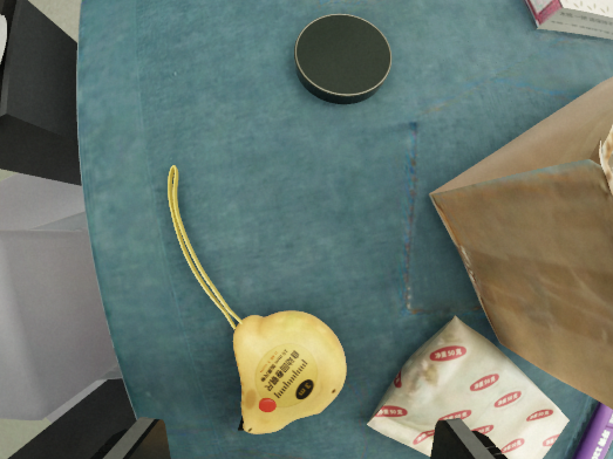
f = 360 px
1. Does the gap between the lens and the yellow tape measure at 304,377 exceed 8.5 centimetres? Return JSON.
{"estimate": true}
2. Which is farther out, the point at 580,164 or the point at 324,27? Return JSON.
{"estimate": "point at 324,27"}
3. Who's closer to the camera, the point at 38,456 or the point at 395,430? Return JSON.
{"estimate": "point at 395,430"}
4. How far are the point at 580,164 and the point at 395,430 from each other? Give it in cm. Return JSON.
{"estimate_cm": 20.7}
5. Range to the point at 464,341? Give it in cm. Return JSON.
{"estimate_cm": 20.7}
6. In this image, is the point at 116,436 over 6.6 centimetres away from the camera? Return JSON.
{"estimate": true}
